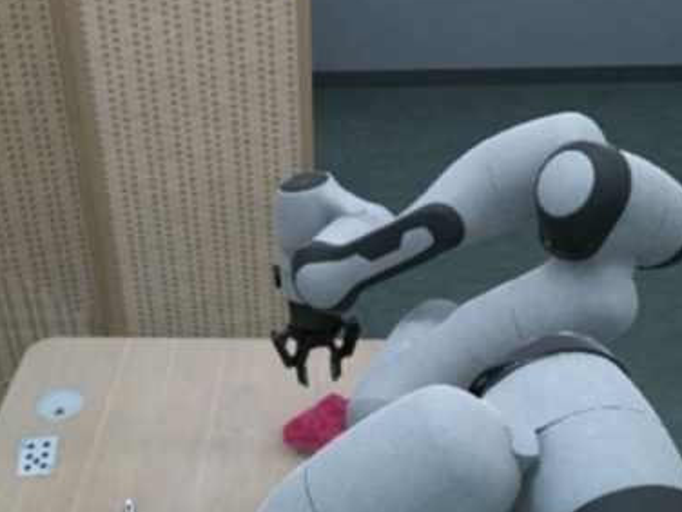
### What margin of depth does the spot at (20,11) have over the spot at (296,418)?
Approx. 0.31 m

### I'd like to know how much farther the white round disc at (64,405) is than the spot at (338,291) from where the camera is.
Approx. 0.46 m

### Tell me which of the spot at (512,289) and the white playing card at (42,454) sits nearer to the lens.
The spot at (512,289)

